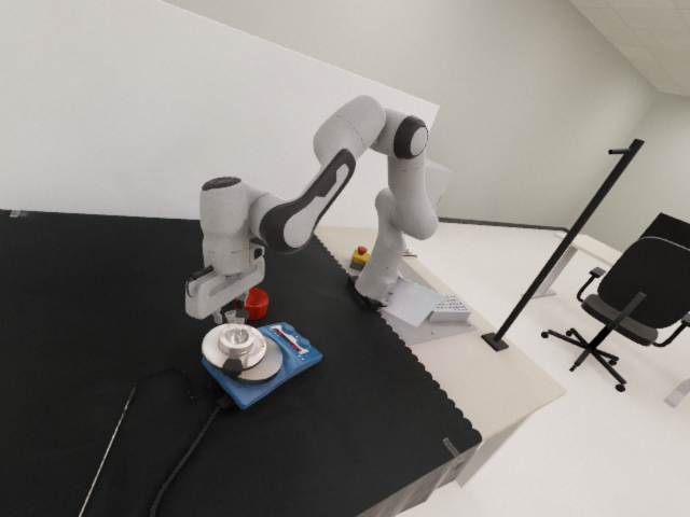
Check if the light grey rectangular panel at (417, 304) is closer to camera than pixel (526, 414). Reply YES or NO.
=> NO.
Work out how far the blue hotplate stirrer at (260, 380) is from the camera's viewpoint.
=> Approx. 69.9 cm.
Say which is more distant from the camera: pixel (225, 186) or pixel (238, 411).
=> Pixel (238, 411).
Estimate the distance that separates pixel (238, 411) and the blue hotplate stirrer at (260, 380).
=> Approx. 8.8 cm.
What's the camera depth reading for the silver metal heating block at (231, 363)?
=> Approx. 66.8 cm.
